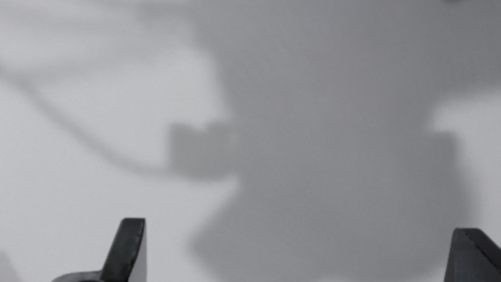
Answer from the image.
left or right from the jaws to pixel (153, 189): Left
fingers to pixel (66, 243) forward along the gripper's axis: 177 millimeters
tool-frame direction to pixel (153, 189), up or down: Down
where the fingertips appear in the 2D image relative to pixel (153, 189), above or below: Below
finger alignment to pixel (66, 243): Left by 121 millimeters and down by 98 millimeters
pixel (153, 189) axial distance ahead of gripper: 176 millimeters
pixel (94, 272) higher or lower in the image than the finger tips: Lower
